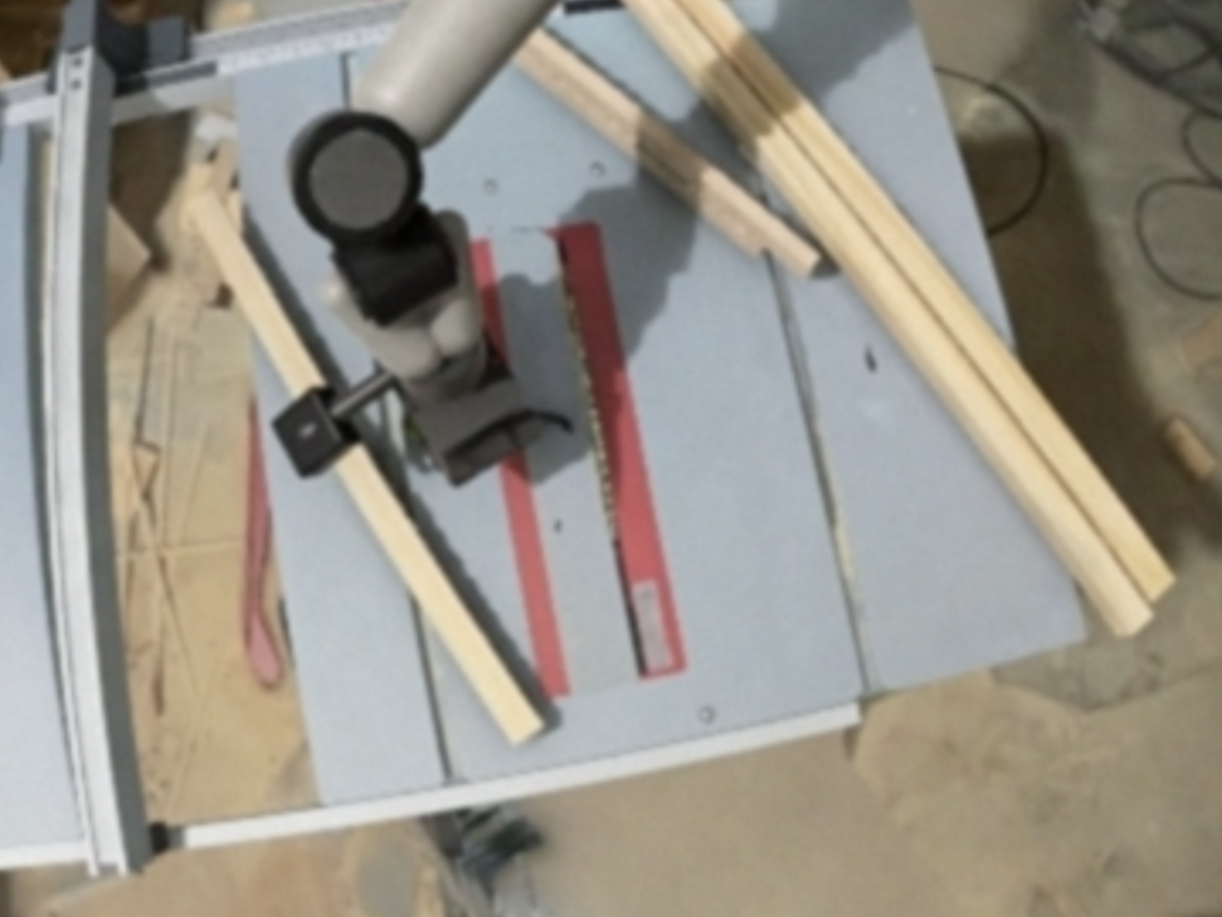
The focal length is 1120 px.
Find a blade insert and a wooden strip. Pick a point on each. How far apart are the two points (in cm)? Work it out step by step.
Blade insert: at (517, 266), depth ~ 79.7 cm
Wooden strip: at (755, 66), depth ~ 83.6 cm
Offset in the image plane ~ 24.0 cm
Depth offset = 83.6 - 79.7 = 3.9 cm
Total distance = sqrt(offset in the image plane**2 + depth offset**2) = sqrt(24.0**2 + 3.9**2) = 24.3 cm
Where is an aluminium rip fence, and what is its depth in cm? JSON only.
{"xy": [79, 331], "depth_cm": 68.8}
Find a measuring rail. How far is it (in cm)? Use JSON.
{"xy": [201, 66], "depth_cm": 80.4}
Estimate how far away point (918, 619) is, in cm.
78.1
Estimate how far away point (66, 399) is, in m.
0.68
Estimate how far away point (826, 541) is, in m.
0.78
